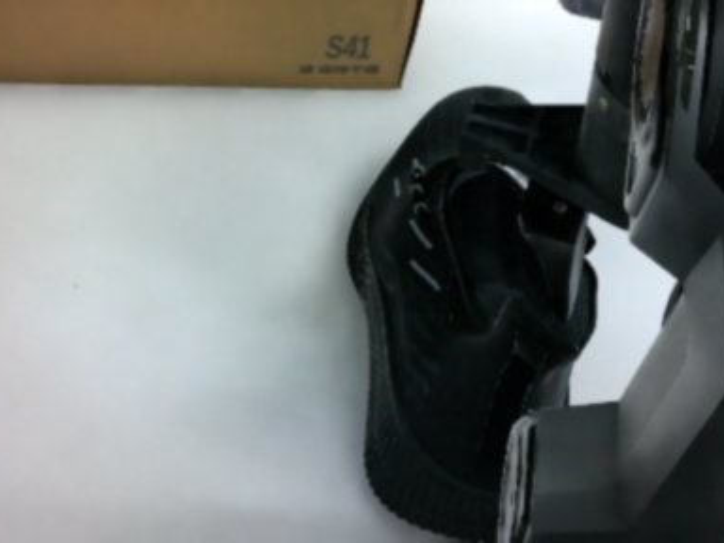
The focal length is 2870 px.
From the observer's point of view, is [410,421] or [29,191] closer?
[410,421]

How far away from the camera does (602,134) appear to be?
3.436 feet

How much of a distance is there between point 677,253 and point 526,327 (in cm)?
36.7

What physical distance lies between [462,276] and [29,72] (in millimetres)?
272

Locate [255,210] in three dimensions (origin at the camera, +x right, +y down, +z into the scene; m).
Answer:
(-0.048, -0.028, 1.305)

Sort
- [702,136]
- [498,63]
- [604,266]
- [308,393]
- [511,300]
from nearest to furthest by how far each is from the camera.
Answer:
[702,136], [511,300], [308,393], [604,266], [498,63]

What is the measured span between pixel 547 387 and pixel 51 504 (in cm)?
20.4

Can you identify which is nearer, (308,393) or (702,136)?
(702,136)

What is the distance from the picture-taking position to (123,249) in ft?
4.172

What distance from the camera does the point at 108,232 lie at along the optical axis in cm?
127.9

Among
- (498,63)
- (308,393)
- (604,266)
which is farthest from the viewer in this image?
(498,63)

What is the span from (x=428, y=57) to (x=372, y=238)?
178 millimetres

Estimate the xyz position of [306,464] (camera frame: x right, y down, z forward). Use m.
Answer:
(-0.023, 0.080, 1.186)

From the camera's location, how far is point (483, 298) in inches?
49.06

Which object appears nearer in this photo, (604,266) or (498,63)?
(604,266)

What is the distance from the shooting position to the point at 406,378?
1177 millimetres

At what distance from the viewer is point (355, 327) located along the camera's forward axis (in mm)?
1254

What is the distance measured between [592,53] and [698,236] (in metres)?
0.708

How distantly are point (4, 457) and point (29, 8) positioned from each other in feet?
0.822

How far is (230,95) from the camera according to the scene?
136.7 cm

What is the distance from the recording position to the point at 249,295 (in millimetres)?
1261

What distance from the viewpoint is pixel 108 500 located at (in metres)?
1.155

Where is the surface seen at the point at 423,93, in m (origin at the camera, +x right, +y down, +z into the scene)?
(0.030, -0.086, 1.389)
